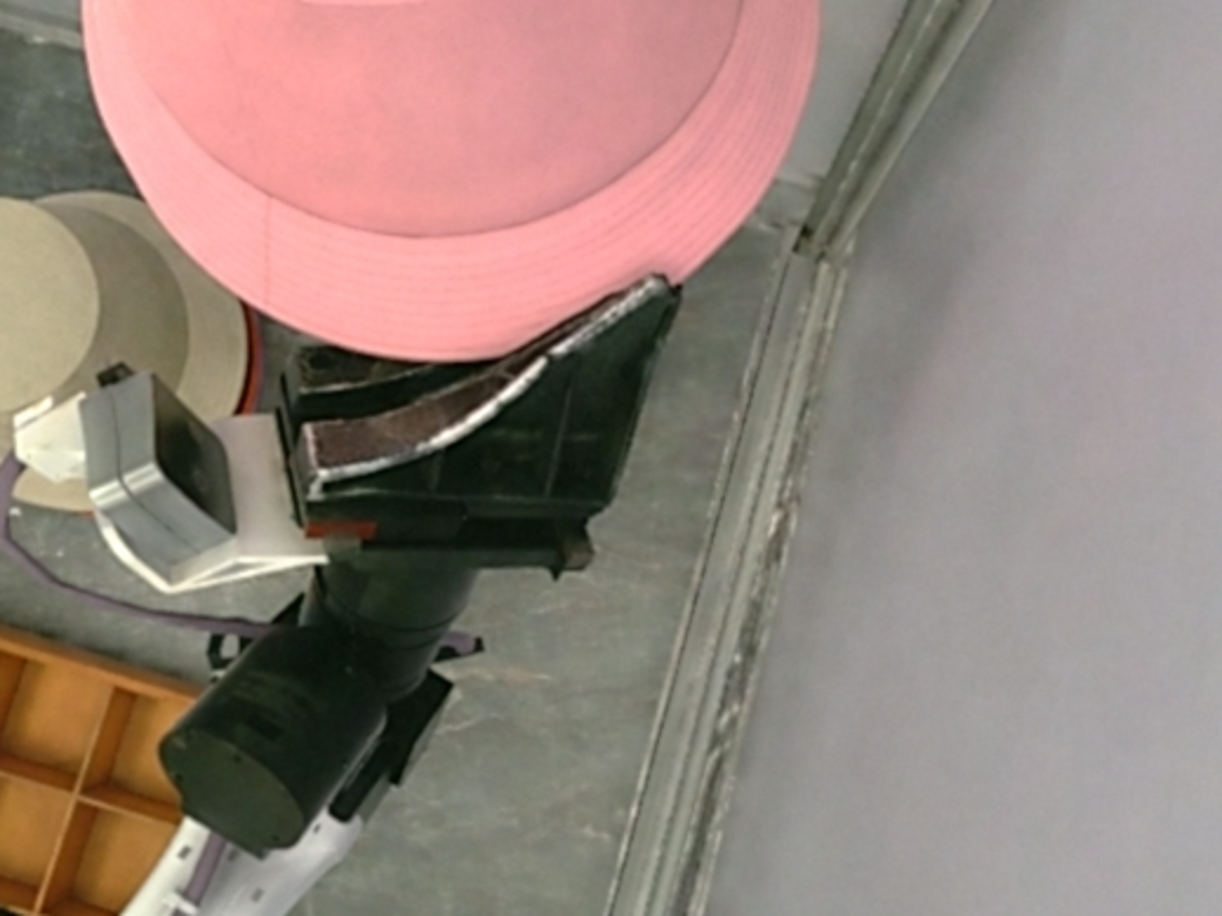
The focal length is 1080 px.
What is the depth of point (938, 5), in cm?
53.6
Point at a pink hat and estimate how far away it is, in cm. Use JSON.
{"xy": [333, 50], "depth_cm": 23.7}
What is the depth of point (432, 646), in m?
0.417
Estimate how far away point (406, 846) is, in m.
0.803
